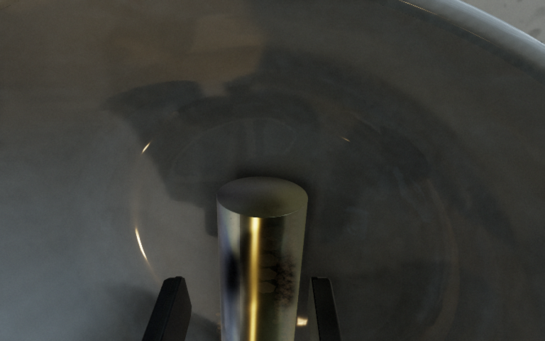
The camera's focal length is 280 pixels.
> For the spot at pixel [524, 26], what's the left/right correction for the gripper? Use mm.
109 right
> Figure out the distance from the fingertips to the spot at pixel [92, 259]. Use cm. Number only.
8
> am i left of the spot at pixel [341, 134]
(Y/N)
Y
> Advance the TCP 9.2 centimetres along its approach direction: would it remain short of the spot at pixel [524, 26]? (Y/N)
N
